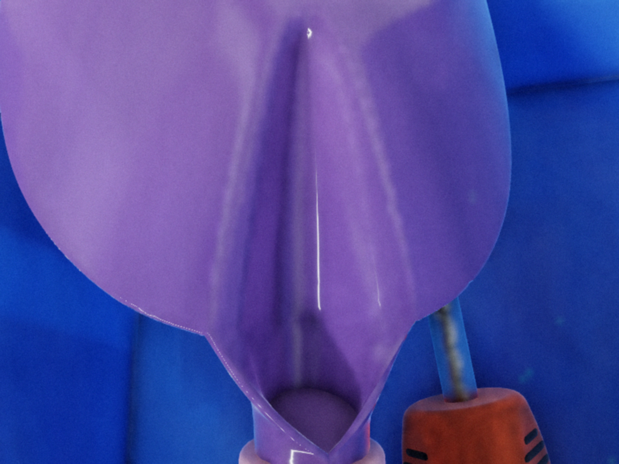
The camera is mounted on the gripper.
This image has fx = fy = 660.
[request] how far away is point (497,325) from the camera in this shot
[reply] 13.8 cm
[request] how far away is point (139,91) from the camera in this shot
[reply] 7.4 cm
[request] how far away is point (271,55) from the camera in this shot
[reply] 7.4 cm
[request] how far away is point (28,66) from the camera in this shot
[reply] 7.8 cm
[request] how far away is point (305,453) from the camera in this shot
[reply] 7.1 cm
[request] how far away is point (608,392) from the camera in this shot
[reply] 12.9 cm
